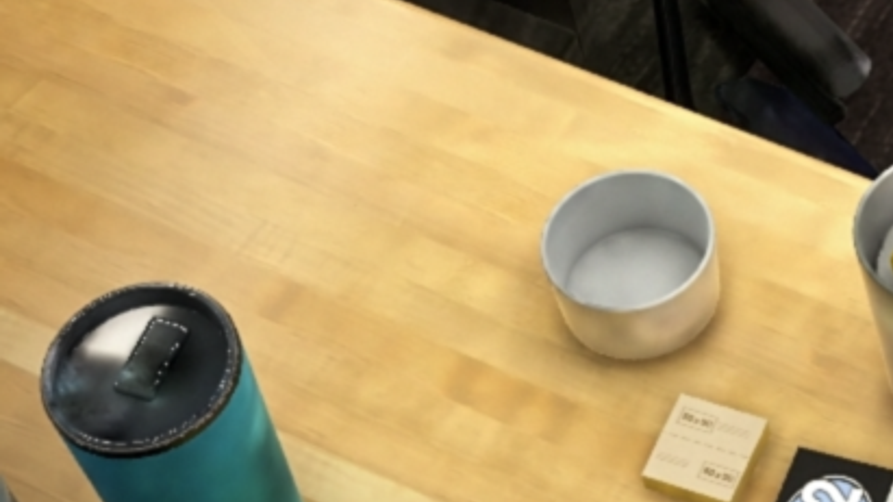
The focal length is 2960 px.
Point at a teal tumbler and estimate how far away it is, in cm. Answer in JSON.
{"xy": [153, 431], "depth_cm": 126.6}
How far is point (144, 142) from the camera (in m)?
1.572
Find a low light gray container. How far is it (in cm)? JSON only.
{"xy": [631, 292], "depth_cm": 148.5}
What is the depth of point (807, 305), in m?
1.477
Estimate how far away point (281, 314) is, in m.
1.501
